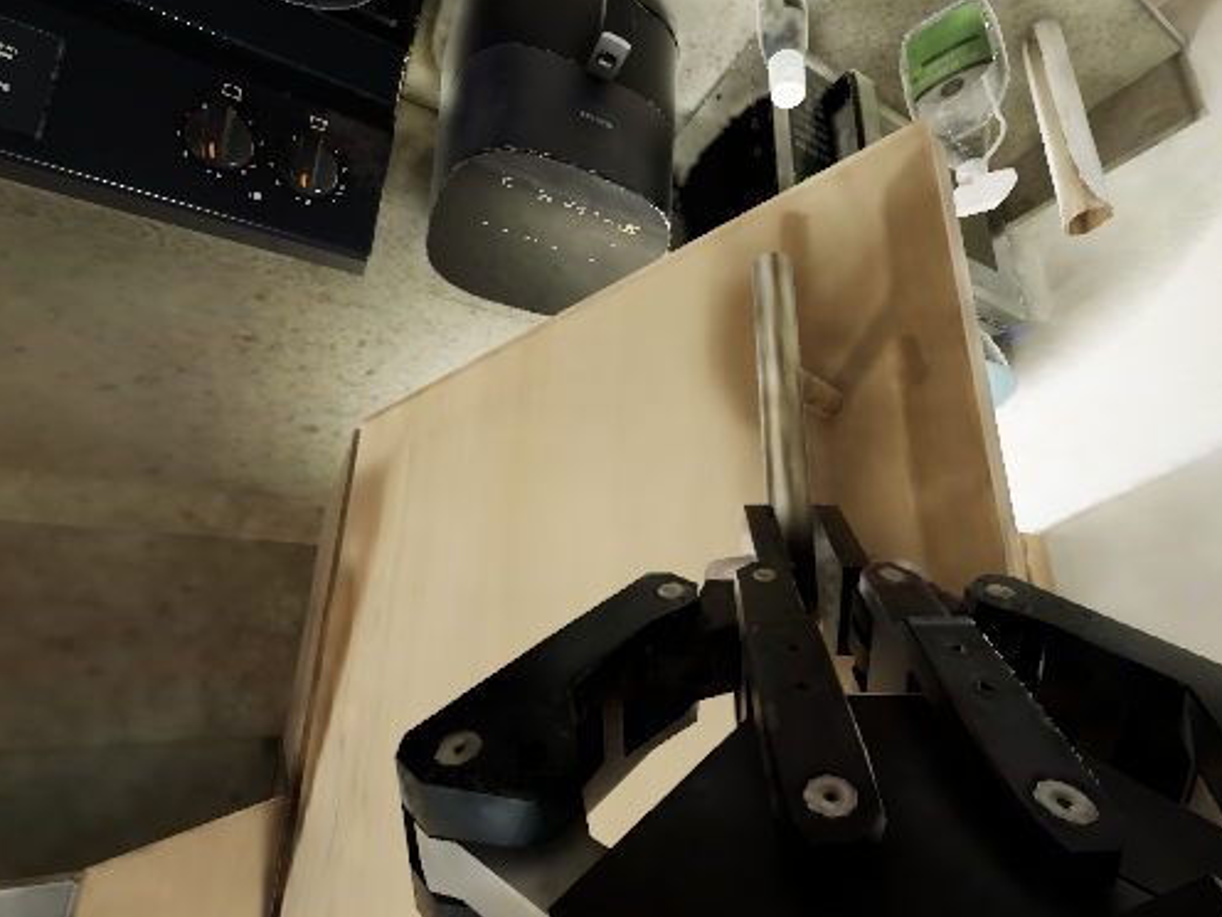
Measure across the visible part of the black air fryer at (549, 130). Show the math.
Real size: about 25.9 cm
Edges: (438, 125), (675, 137)
Size in pixels = sqrt((675 - 438)^2 + (137 - 125)^2) = 237 px
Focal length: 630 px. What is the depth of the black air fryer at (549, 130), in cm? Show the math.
Depth = focal length * real size / size in pixels = 630 * 25.9 / 237 = 68.8 cm
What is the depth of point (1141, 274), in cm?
83.3
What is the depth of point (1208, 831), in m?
0.07
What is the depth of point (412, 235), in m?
0.83
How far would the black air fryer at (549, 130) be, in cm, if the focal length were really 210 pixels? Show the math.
Depth = focal length * real size / size in pixels = 210 * 25.9 / 237 = 22.9 cm
